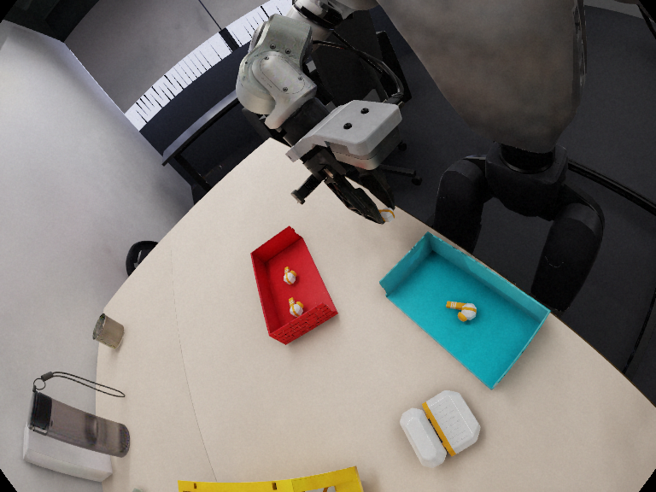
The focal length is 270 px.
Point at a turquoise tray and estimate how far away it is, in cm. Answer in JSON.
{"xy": [498, 306], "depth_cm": 21.7}
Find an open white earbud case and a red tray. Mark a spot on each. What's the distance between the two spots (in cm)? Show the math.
Open white earbud case: at (459, 416), depth ~ 16.5 cm
Red tray: at (272, 309), depth ~ 33.3 cm
Offset across the image ~ 17.8 cm
Depth offset = 33.3 - 16.5 = 16.8 cm
Total distance = sqrt(offset across the image**2 + depth offset**2) = sqrt(17.8**2 + 16.8**2) = 24.5 cm
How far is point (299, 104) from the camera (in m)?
0.20
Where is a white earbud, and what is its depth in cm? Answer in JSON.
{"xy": [471, 311], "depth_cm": 21.6}
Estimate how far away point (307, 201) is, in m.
0.46
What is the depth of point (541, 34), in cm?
11.6
